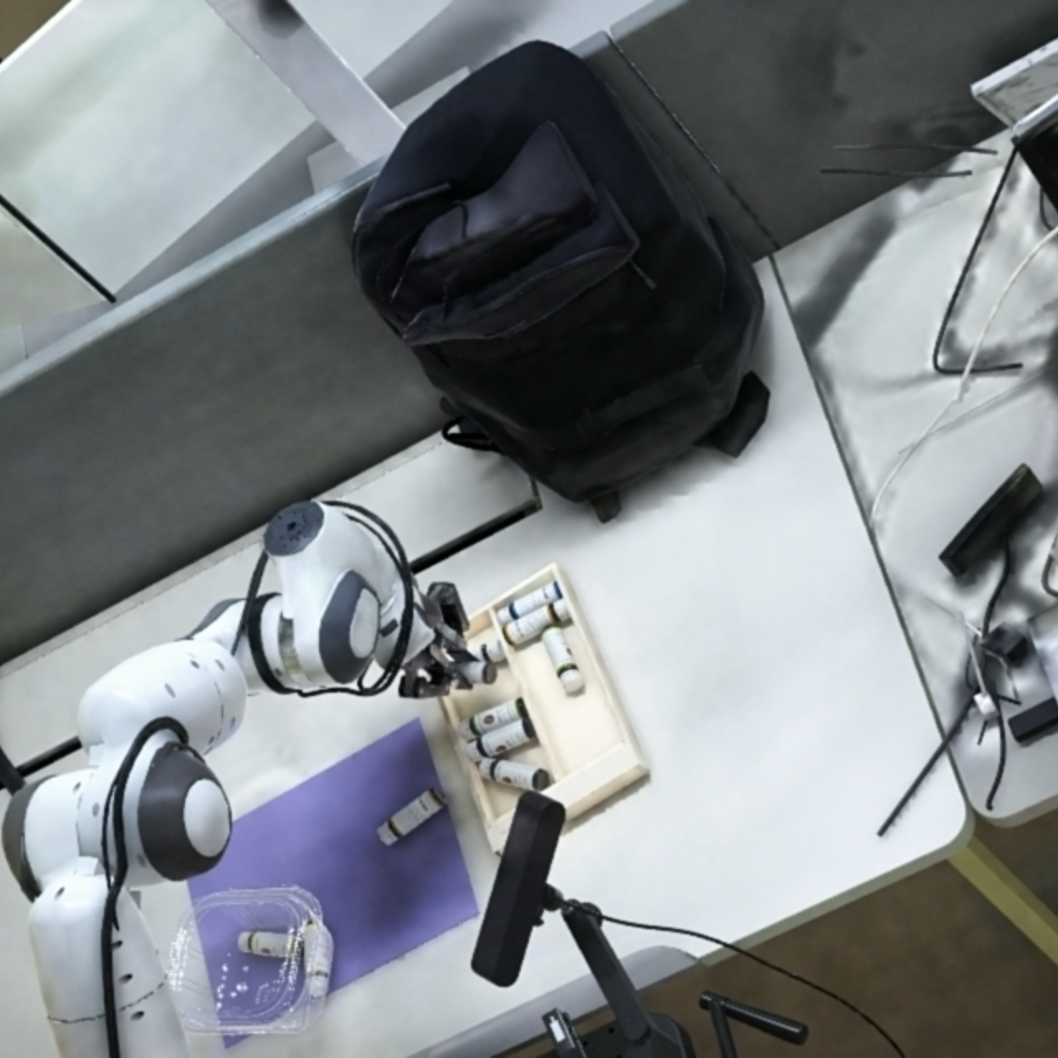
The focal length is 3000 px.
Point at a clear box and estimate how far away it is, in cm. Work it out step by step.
Location: (225, 959)
Edges: (168, 964), (332, 956)
Span in the image = √((332 - 168)² + (964 - 956)²) = 164 px
Real span ≈ 17.8 cm
Distance from the camera = focal length · real span / span in the image = 3000 · 17.8 / 164 = 325.6 cm
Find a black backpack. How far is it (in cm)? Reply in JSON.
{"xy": [523, 162], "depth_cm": 299.8}
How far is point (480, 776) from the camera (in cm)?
321.8
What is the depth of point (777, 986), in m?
3.747
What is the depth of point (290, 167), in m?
3.810
